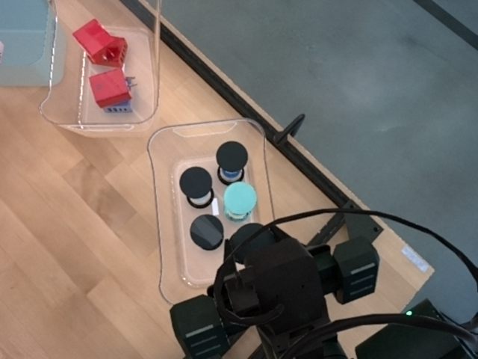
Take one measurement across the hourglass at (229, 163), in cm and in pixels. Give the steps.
Real size ≈ 4.1 cm
Edges: (217, 163), (246, 163)
Size in pixels = 246 - 217 = 29 px
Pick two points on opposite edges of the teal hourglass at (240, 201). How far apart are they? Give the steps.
Real size ≈ 4.4 cm
Edges: (224, 201), (256, 201)
Size in pixels = 256 - 224 = 32 px
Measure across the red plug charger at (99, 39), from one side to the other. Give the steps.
Real size ≈ 4.9 cm
Edges: (85, 52), (107, 32)
Size in pixels = √((107 - 85)² + (52 - 32)²) = 30 px
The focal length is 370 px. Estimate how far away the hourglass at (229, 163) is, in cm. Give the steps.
Depth = focal length · real size / size in pixels = 370 · 4.1 / 29 = 52.3 cm
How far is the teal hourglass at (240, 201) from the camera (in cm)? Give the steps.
Depth = focal length · real size / size in pixels = 370 · 4.4 / 32 = 50.9 cm
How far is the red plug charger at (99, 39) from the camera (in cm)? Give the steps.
Depth = focal length · real size / size in pixels = 370 · 4.9 / 30 = 60.4 cm
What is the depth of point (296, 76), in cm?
152.4
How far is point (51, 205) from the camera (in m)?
0.61
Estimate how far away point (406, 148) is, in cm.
147.3
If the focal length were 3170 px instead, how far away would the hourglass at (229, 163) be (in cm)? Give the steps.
Depth = focal length · real size / size in pixels = 3170 · 4.1 / 29 = 448.2 cm
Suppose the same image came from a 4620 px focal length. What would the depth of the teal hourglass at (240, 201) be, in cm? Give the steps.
Depth = focal length · real size / size in pixels = 4620 · 4.4 / 32 = 635.2 cm
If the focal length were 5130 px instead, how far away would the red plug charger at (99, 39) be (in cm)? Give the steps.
Depth = focal length · real size / size in pixels = 5130 · 4.9 / 30 = 837.9 cm
